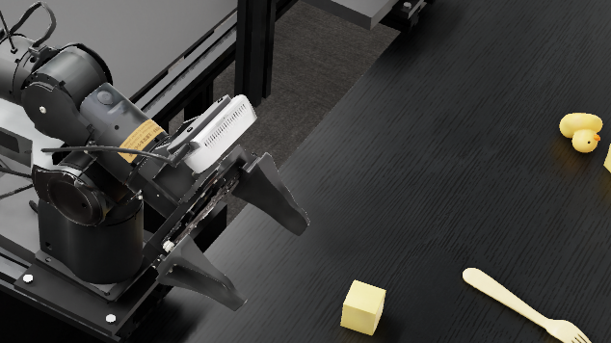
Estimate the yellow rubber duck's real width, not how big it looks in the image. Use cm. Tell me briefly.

Around 4 cm across.

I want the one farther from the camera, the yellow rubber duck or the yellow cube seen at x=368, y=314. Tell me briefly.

It would be the yellow rubber duck.

